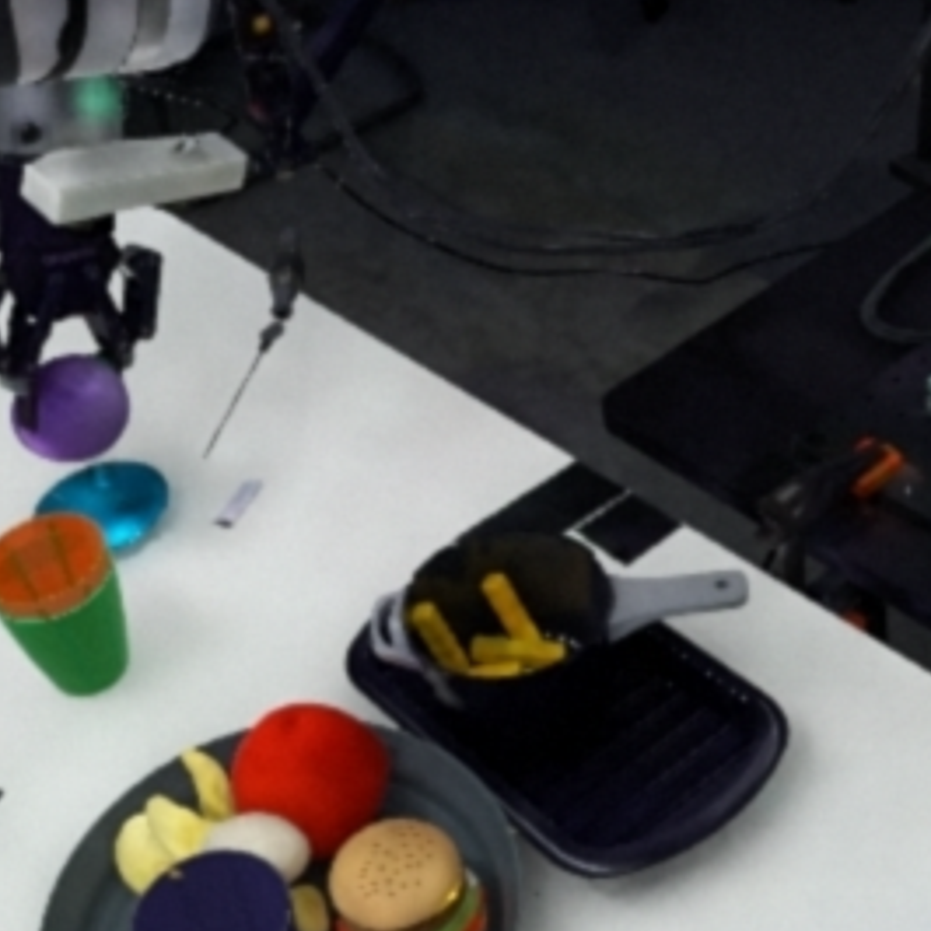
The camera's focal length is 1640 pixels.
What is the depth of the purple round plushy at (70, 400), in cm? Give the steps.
Actual span ~ 6.9 cm
Opposite edges: (70, 353), (70, 462)
Span in the image = 462 - 353 = 109 px
Depth = focal length * actual span / span in the image = 1640 * 6.9 / 109 = 103.8 cm
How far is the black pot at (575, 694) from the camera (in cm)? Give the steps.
Actual span ~ 11.0 cm
Opposite edges: (490, 532), (615, 677)
Span in the image = sqrt((615 - 490)**2 + (677 - 532)**2) = 191 px
Depth = focal length * actual span / span in the image = 1640 * 11.0 / 191 = 94.5 cm
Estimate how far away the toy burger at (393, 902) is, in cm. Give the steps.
Actual span ~ 7.2 cm
Opposite edges: (339, 914), (478, 886)
Span in the image = sqrt((478 - 339)**2 + (914 - 886)**2) = 142 px
Depth = focal length * actual span / span in the image = 1640 * 7.2 / 142 = 83.2 cm
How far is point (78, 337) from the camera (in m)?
1.318
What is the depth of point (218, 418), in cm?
120.3
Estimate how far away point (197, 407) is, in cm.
121.7
